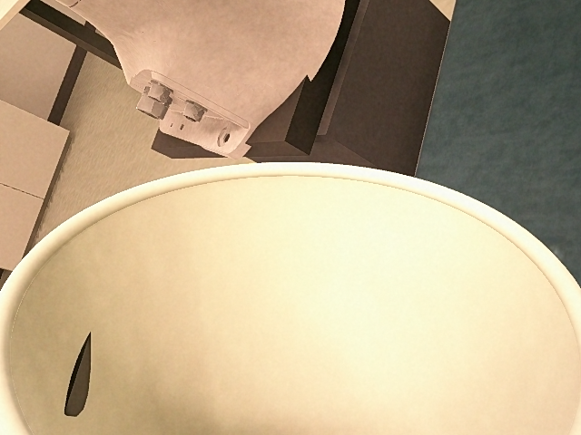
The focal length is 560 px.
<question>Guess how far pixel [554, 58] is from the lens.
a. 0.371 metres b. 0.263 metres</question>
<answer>b.</answer>
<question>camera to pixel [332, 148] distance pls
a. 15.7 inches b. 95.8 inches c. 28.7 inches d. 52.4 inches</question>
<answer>a.</answer>
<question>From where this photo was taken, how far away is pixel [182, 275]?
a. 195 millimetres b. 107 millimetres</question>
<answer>b.</answer>
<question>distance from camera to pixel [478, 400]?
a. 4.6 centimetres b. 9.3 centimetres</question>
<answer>b.</answer>
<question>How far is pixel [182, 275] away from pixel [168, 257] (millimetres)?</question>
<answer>5 millimetres</answer>
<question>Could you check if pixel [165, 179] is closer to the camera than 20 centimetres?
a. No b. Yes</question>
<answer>b.</answer>
